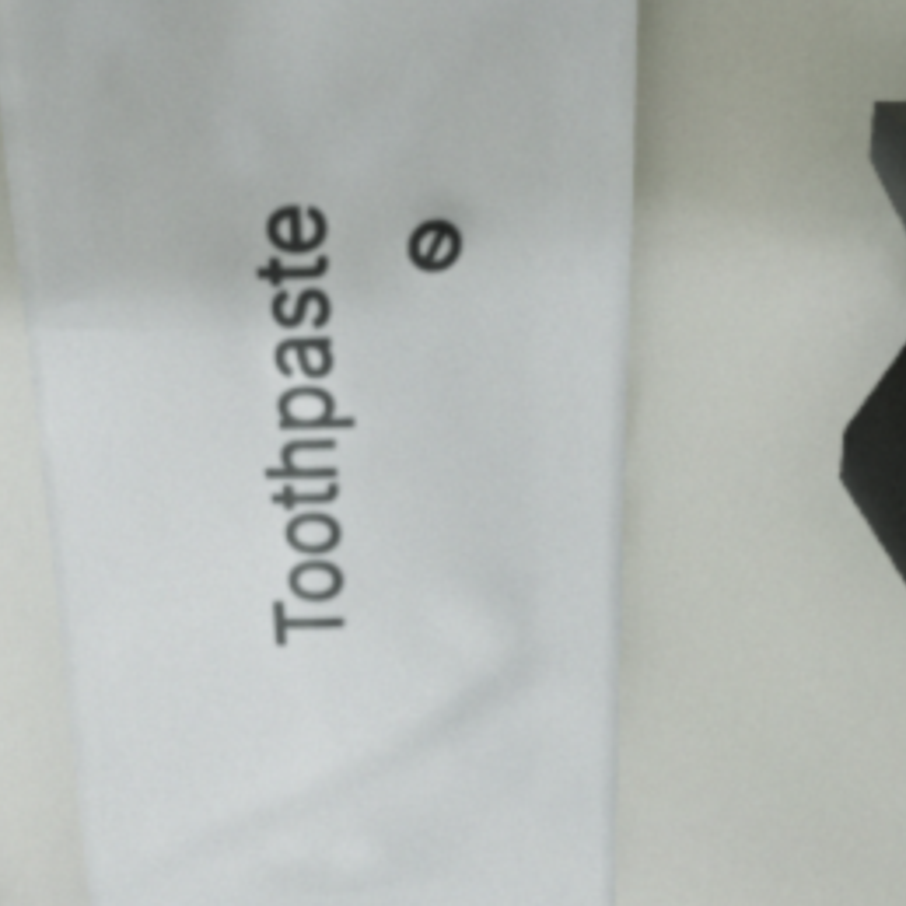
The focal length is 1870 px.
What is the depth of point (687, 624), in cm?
13.4
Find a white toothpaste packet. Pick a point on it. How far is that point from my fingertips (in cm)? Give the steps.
Where the fingertips would meet: at (332, 280), depth ≈ 10.4 cm
White toothpaste packet: at (222, 295), depth ≈ 11.9 cm
Ahead = object depth - fingertip depth = 11.9 - 10.4 = 1.5 cm
Right of the fingertips ≈ -0.7 cm
Down from the fingertips ≈ 0.0 cm
Straight-line distance = √(ahead² + right² + down²) = √(1.5² + (-0.7)² + 0.0²) = 1.7 cm
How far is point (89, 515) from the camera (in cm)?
12.8
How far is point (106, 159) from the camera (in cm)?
11.7
